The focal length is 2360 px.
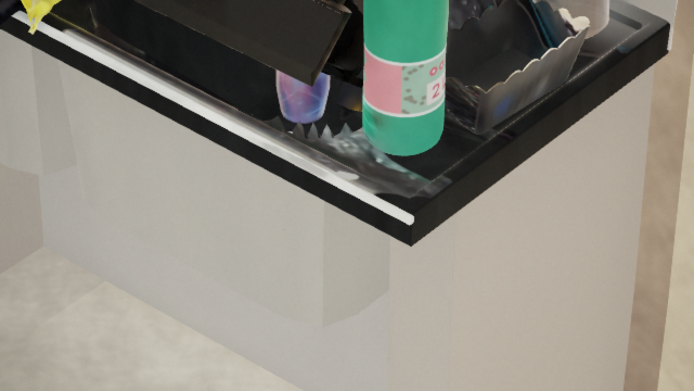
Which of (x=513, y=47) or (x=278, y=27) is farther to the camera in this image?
(x=513, y=47)

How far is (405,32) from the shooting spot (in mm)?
2408

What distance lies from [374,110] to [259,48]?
0.177 meters

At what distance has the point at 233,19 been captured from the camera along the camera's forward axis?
2.341 metres

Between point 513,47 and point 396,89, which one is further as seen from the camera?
point 513,47

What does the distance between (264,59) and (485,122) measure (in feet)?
0.940

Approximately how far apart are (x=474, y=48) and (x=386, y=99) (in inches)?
8.24

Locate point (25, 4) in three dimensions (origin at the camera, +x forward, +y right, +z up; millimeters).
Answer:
(2670, -363, 215)

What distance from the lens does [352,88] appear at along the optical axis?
2.830 metres

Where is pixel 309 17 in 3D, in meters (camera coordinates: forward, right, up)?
(2.356, -0.037, 0.177)

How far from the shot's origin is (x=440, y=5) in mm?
2410

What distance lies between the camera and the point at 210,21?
234.1cm

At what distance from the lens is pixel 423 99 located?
2464 mm

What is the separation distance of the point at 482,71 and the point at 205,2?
0.428 m

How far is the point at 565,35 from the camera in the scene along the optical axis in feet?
8.607

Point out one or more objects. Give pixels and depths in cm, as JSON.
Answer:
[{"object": "green bottle", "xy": [395, 98], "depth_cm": 245.9}, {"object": "dark grey basket", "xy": [486, 79], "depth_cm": 262.9}]

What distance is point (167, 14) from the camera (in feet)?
7.695
